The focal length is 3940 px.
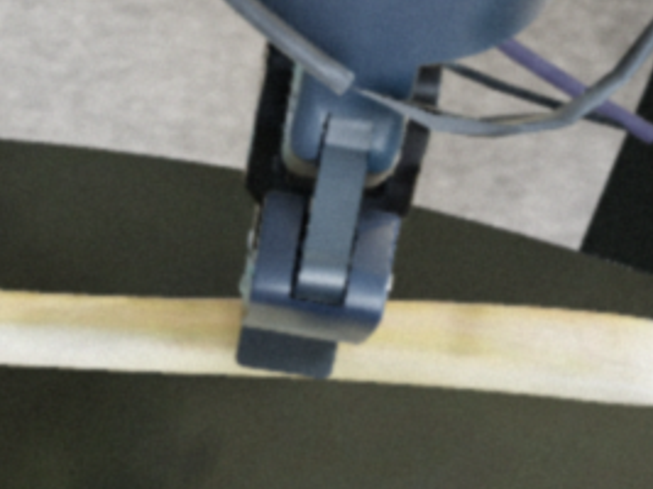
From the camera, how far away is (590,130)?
2104 mm

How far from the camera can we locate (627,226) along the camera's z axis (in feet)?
6.378

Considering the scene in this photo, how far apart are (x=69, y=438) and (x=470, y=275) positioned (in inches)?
4.45

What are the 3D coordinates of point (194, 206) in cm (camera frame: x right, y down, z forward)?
(-3.4, -1.0, 100.9)

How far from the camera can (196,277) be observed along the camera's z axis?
3.251 ft

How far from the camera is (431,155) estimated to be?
82.30 inches

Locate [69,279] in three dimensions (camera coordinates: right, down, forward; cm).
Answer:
(-6.4, 0.9, 99.0)

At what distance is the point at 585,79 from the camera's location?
2.132 m

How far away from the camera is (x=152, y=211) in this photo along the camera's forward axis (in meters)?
1.007

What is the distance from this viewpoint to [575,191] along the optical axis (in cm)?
207.2

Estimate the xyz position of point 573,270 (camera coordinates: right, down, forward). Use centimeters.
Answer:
(6.2, 0.6, 99.4)

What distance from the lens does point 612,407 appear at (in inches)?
37.84

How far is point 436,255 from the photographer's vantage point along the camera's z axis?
997 millimetres
